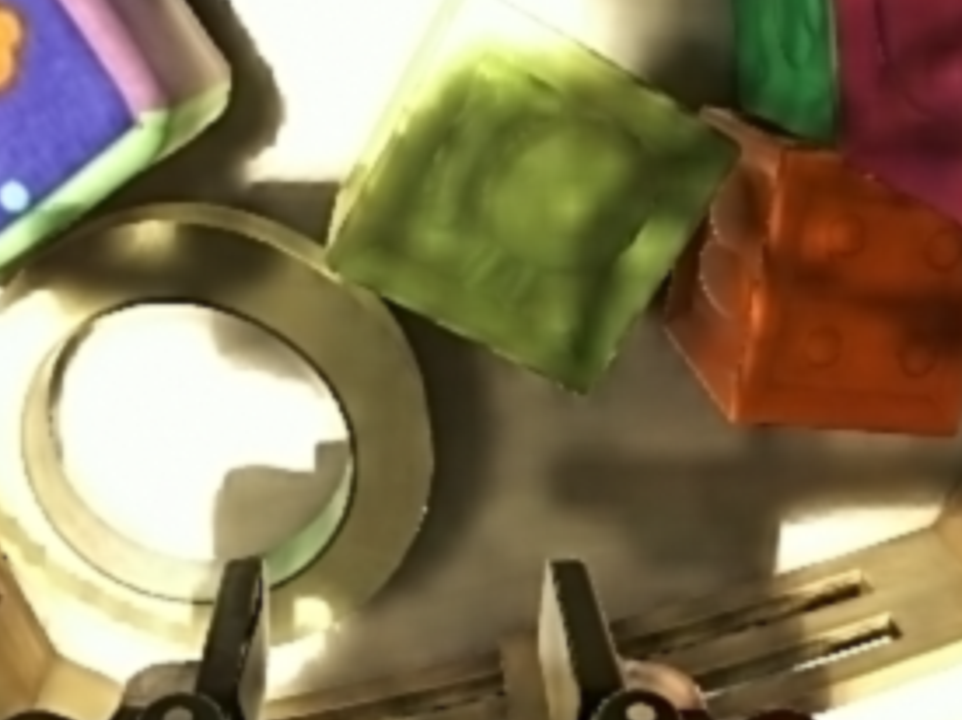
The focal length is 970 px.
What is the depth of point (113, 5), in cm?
12.8
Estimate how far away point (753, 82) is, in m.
0.192
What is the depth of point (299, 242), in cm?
20.7
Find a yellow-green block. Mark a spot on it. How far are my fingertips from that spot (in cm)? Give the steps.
Where the fingertips would meet: at (402, 591), depth: about 17.4 cm
Yellow-green block: at (477, 214), depth: about 16.3 cm
Forward = object depth - fingertip depth = 16.3 - 17.4 = -1.1 cm
Right of the fingertips: about 1.2 cm
Down from the fingertips: about -6.6 cm
Total distance = sqrt(forward^2 + right^2 + down^2) = sqrt((-1.1)^2 + 1.2^2 + (-6.6)^2) = 6.8 cm
